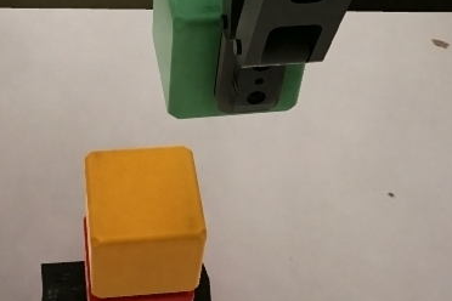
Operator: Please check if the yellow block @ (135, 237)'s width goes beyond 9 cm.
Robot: No.
